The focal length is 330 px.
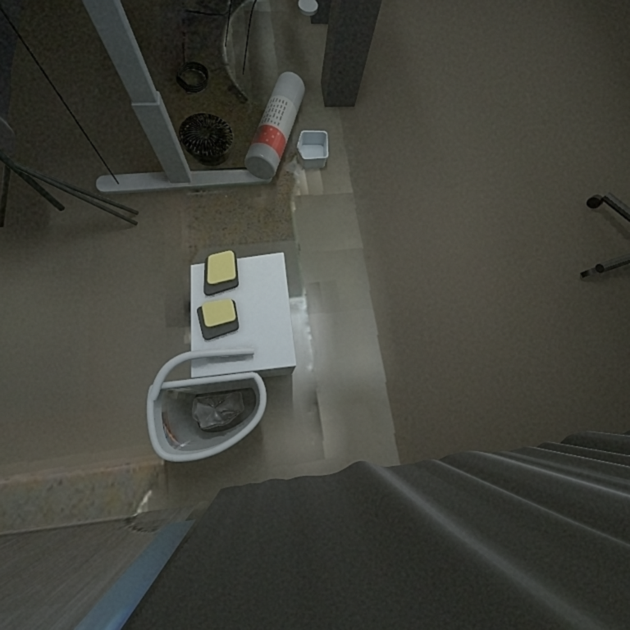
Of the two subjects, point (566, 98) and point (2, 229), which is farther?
point (566, 98)

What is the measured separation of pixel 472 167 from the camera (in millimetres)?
1482

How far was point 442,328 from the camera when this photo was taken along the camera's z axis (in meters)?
1.273

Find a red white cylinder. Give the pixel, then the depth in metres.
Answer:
(276, 132), 1.246 metres

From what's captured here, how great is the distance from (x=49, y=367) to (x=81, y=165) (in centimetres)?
78.9

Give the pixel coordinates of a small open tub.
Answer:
(312, 159)

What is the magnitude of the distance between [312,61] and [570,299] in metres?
1.573

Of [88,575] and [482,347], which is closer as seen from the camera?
[88,575]

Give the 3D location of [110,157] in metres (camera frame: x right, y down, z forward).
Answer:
(-0.820, -0.629, 1.304)

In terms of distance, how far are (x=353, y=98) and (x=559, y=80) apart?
1.140m

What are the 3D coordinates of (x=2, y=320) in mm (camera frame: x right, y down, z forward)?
(-1066, 18, 1111)

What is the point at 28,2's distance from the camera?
144.9 cm

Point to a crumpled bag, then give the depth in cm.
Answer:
(218, 410), 91.9 cm

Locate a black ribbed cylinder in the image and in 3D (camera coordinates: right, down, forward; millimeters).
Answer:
(197, 140), at (-471, -698, 1302)

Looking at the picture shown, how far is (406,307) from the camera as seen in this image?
50.37 inches

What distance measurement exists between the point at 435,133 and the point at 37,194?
5.507 ft

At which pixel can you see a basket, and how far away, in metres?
(163, 417), 0.854 metres

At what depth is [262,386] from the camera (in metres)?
0.832

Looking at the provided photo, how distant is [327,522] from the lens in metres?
0.661

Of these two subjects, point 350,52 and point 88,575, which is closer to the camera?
point 88,575

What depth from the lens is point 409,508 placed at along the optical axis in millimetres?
626

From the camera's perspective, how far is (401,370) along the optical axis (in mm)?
1215
